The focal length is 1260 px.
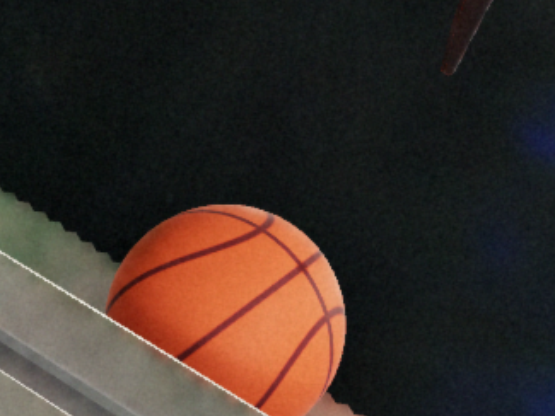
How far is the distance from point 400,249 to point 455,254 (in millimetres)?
17

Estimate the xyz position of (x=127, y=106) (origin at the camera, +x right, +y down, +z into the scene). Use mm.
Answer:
(-49, -33, 409)

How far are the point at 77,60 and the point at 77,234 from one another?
68 millimetres

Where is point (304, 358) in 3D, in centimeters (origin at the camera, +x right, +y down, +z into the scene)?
(0.7, 3.7, 30.8)

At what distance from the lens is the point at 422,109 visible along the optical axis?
0.41 metres

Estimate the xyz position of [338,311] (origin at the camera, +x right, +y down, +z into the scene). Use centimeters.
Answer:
(1.6, 2.6, 32.1)

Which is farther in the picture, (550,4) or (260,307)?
(550,4)

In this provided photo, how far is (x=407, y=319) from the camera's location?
369 mm

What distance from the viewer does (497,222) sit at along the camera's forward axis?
15.34 inches

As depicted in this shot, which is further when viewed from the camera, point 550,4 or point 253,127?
point 550,4

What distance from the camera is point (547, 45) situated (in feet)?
1.41

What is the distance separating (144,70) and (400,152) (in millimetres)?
89

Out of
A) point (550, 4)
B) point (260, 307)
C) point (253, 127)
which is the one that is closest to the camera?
point (260, 307)

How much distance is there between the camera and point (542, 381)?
14.18 inches

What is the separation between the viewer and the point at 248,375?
0.30m

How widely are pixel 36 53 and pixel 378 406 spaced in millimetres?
166

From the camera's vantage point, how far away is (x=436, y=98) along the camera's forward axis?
0.42 meters

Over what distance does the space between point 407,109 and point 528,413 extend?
11.1cm

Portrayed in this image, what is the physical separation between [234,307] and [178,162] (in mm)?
106

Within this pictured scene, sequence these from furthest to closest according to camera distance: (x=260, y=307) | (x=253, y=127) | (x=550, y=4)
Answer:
(x=550, y=4)
(x=253, y=127)
(x=260, y=307)

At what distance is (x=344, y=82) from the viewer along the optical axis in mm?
418

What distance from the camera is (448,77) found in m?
0.42
